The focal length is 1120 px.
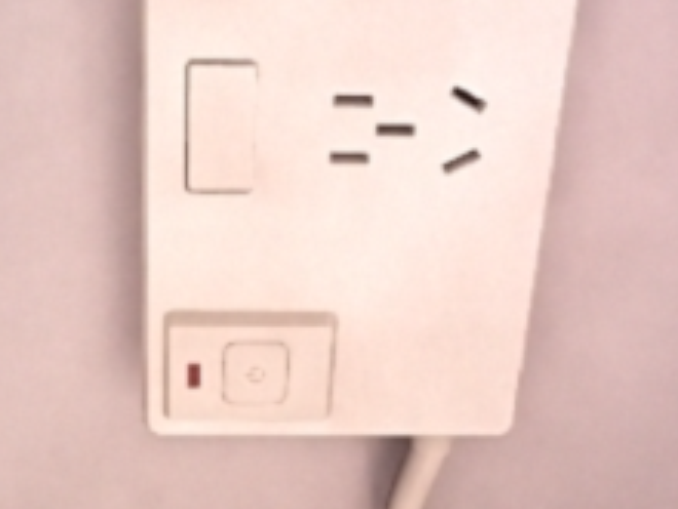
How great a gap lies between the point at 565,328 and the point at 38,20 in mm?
151

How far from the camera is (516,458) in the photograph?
0.31 m

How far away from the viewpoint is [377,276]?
248mm

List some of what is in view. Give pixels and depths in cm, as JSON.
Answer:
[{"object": "white power strip", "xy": [300, 195], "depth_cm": 23.6}]

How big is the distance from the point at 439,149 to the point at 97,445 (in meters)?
0.12

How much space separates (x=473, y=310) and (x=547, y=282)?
37 mm

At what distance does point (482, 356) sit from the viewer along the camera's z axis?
261 millimetres

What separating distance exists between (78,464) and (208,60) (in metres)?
0.13

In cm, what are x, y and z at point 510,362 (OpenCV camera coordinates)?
(3.8, 2.4, 26.3)

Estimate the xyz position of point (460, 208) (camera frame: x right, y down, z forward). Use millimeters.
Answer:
(25, -10, 242)

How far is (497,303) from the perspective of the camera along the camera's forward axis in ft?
0.84

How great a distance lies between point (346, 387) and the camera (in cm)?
26.1

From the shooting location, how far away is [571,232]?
27.9 centimetres

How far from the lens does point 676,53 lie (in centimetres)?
26.0

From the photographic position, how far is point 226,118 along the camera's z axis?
22.5 cm
